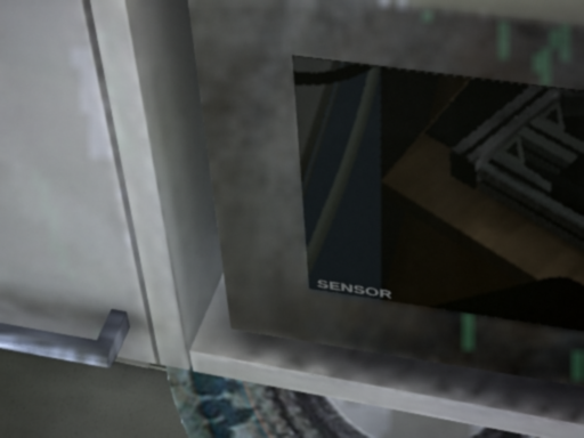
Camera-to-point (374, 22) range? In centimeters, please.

69.5

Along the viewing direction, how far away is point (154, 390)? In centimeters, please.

153.3

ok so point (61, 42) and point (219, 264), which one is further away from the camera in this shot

point (219, 264)

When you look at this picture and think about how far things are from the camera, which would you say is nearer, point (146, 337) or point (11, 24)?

point (11, 24)

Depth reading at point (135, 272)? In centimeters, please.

86.0

